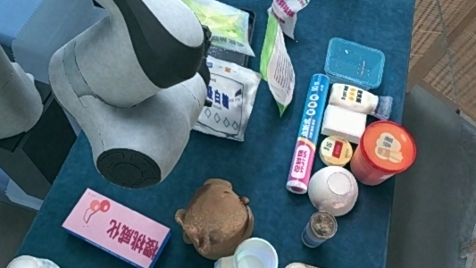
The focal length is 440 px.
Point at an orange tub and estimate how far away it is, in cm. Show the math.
Location: (366, 174)
Endpoints: (352, 156), (382, 181)
Span in the image = sqrt((382 - 352)^2 + (181 - 156)^2) = 39 px
Actual span: about 8.2 cm
Distance from the camera = focal length * actual span / span in the image = 440 * 8.2 / 39 = 92.5 cm
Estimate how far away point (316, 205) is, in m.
0.94
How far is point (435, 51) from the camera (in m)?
1.84
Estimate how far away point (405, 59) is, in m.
1.18
